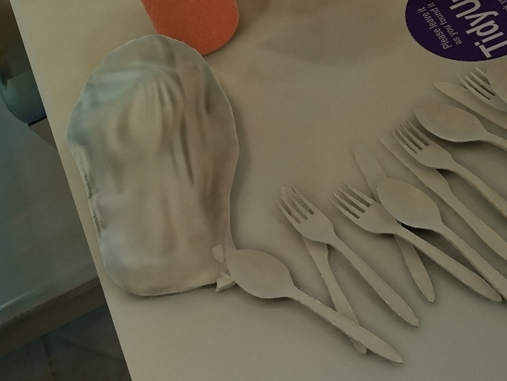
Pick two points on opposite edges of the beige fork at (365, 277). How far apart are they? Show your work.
True span ~ 12.0 cm
Edges: (306, 218), (414, 327)
Span in pixels = sqrt((414 - 306)**2 + (327 - 218)**2) = 153 px
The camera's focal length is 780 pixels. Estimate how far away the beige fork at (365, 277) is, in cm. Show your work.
Distance from the camera = focal length * true span / span in pixels = 780 * 12.0 / 153 = 61.2 cm
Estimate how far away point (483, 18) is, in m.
0.67
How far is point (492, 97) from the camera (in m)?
0.63
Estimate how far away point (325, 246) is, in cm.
59.8
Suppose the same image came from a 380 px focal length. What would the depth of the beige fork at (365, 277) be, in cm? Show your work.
Distance from the camera = focal length * true span / span in pixels = 380 * 12.0 / 153 = 29.8 cm
